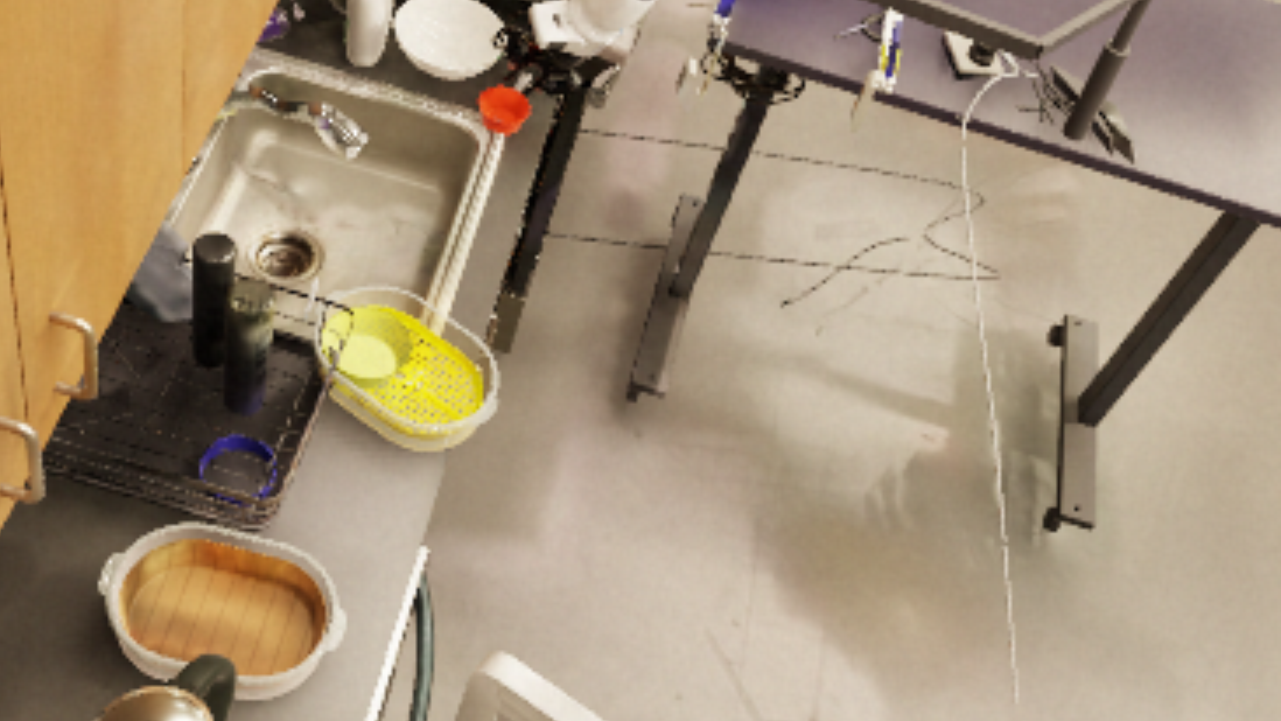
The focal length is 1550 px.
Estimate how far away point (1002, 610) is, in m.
3.091
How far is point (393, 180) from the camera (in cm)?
245.3
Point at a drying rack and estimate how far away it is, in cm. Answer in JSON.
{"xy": [183, 376], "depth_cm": 197.0}
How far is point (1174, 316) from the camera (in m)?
3.003
